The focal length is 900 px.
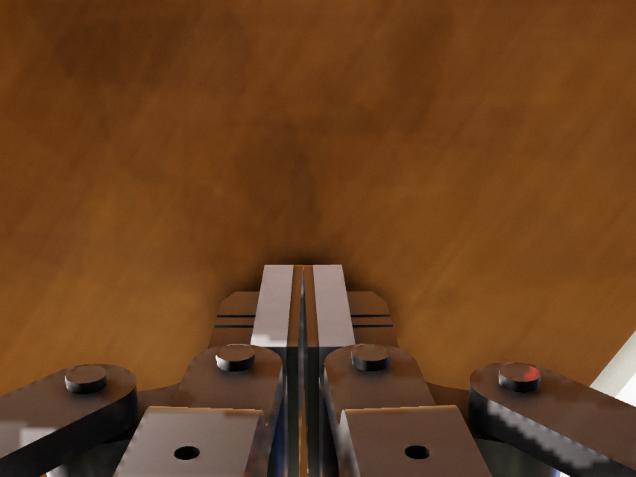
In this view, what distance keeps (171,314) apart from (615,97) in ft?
0.285

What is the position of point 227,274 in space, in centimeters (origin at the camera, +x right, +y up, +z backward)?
(-1.6, -0.7, -16.4)

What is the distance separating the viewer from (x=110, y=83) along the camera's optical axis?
0.158 m

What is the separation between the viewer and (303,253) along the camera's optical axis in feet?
0.531

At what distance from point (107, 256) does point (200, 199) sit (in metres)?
0.021

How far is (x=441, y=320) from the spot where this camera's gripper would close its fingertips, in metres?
0.026

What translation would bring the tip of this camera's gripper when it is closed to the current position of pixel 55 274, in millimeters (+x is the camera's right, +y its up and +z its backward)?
(-46, 9, -11)

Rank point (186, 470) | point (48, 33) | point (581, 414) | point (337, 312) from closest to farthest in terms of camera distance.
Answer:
point (186, 470), point (581, 414), point (337, 312), point (48, 33)

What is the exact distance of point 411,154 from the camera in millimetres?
156

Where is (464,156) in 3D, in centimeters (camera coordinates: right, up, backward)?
(2.5, 1.4, -15.6)

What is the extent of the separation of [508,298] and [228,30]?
0.068 m

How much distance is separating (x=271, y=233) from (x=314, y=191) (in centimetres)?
1.1

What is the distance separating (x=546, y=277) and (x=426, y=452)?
0.079 m

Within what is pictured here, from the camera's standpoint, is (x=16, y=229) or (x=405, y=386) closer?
(x=405, y=386)

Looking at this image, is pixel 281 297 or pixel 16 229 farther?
pixel 16 229

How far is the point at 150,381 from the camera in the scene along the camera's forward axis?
17.0 centimetres

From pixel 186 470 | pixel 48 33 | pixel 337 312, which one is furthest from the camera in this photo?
pixel 48 33

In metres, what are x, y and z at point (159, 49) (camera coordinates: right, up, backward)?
(-0.027, 0.033, -0.156)

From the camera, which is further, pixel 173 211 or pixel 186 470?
pixel 173 211

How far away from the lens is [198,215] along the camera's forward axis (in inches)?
6.38

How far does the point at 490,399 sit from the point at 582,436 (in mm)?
12

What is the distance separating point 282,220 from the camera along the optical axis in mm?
161

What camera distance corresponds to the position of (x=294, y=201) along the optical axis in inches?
6.30

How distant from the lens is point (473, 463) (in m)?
0.085

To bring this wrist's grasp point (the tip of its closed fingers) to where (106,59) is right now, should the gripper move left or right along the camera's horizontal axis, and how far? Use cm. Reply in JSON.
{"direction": "left", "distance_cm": 3.4}

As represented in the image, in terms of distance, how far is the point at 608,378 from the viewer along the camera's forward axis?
17.8 cm
